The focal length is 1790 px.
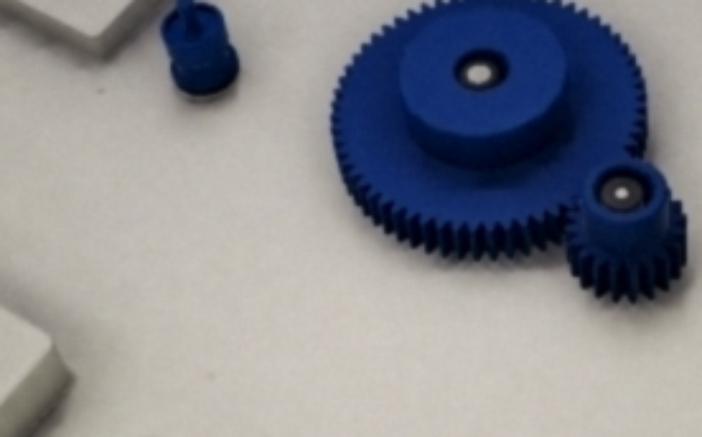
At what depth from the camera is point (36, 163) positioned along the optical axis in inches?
14.77

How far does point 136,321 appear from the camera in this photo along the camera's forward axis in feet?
1.14

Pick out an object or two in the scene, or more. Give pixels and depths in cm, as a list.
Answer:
- small blue cylinder [207,62]: 37.2 cm
- blue small gear [616,257]: 32.7 cm
- large blue gear [512,189]: 34.1 cm

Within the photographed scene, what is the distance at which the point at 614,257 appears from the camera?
327mm

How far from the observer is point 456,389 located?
32.8cm

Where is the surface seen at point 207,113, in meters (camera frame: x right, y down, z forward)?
(-0.030, -0.022, 0.377)

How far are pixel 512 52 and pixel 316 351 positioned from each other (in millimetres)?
70

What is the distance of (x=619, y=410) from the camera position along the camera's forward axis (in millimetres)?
321

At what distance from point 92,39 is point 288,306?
3.18 inches

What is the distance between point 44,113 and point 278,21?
54 mm

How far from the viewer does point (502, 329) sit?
0.33 m

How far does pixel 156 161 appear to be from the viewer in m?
0.37

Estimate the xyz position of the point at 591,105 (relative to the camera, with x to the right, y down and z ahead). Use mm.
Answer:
(47, -22, 350)

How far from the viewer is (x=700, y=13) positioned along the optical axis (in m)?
0.37
